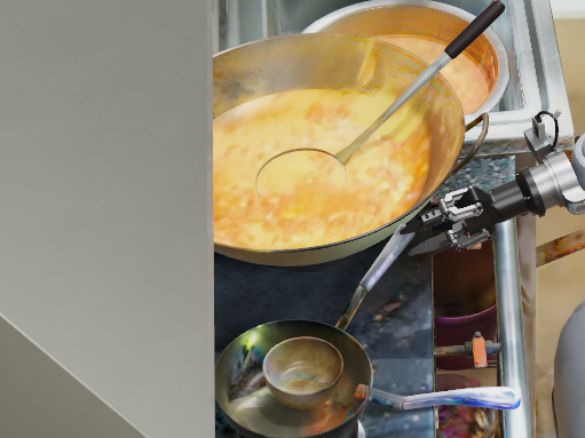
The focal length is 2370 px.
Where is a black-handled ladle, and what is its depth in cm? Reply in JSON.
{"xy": [460, 39], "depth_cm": 357.5}
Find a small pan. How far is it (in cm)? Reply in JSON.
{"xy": [300, 383], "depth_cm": 323.4}
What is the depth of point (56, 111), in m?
1.88
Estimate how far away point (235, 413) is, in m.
3.20
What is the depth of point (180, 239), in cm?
194.8
